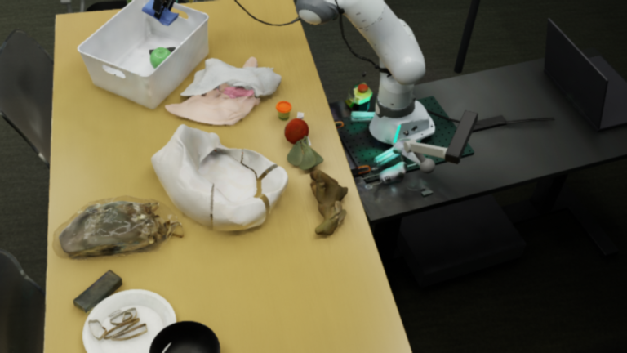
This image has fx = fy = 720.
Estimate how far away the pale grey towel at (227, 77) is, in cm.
253.2
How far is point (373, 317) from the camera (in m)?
1.895
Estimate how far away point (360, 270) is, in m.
1.992
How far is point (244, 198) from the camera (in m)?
2.146
